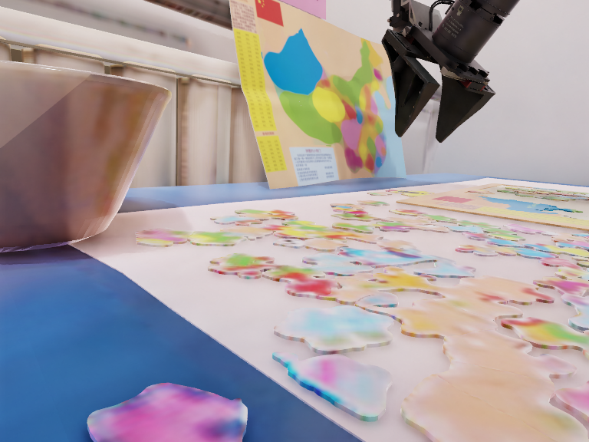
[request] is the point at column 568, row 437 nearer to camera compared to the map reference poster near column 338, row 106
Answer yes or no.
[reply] yes
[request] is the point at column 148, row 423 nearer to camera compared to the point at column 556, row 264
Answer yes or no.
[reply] yes
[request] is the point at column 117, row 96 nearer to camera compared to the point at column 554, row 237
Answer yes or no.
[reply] yes
